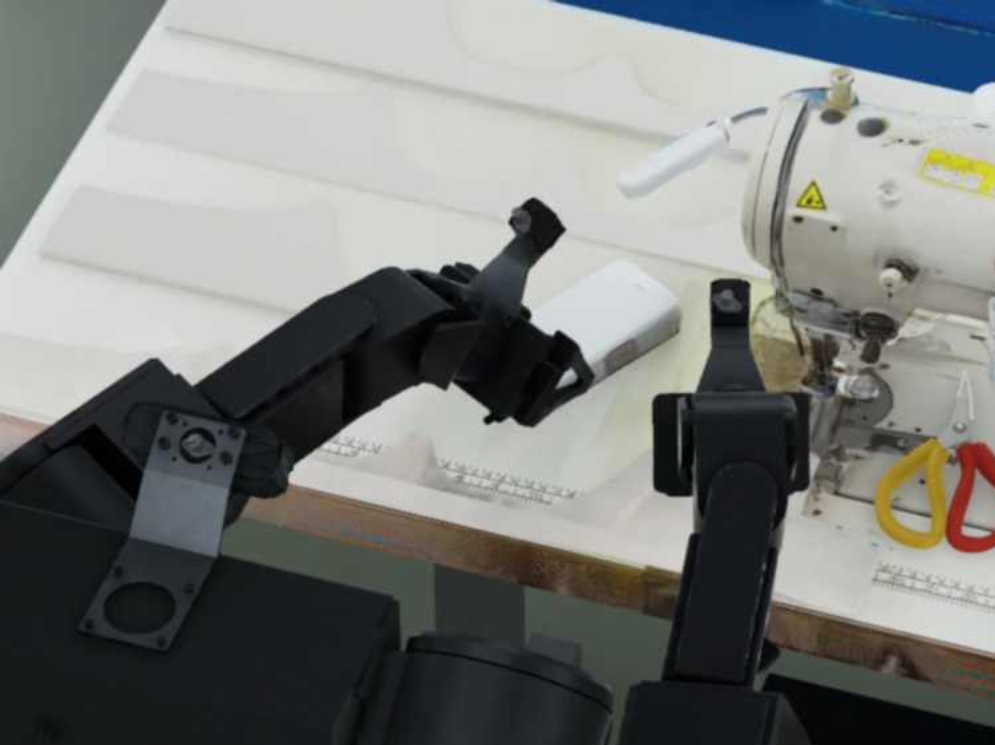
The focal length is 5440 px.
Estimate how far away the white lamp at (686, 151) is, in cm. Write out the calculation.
Physical size ≈ 8.6 cm
Edges: (621, 194), (723, 127)
Apparent size = √((723 − 621)² + (194 − 127)²) = 122 px
Depth = focal length × physical size / apparent size = 5440 × 8.6 / 122 = 383.5 cm
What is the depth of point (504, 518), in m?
3.678
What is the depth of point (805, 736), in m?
3.384
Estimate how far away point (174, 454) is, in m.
3.028
